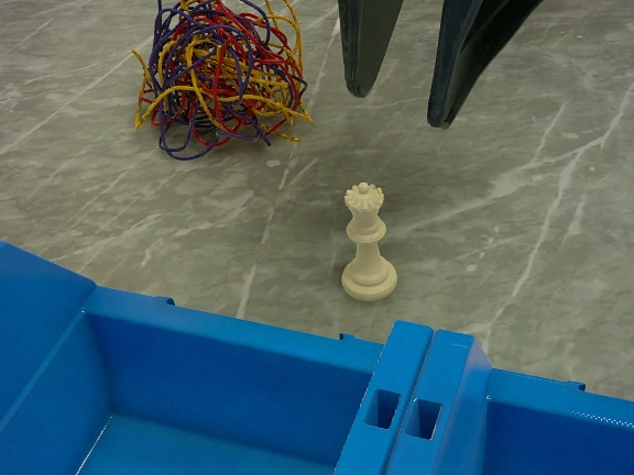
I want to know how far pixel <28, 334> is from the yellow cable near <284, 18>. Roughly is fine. 25 centimetres.
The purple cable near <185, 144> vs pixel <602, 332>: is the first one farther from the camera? Yes.
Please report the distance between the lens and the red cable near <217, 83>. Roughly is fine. 49 centimetres.
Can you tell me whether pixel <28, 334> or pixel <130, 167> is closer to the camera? Pixel <28, 334>.
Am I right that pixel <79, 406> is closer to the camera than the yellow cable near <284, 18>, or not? Yes.
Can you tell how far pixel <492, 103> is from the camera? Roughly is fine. 53 centimetres.
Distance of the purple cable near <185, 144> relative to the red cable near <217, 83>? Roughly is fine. 4 centimetres.
